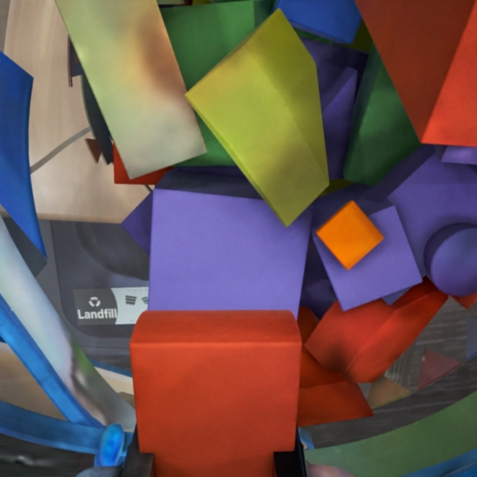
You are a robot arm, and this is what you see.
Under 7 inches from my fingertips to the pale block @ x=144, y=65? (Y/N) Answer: Y
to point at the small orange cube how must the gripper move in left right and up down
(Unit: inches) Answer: right: 2.1 inches and up: 0.8 inches
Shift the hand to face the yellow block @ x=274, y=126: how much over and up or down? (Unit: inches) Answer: right: 0.7 inches and up: 2.6 inches
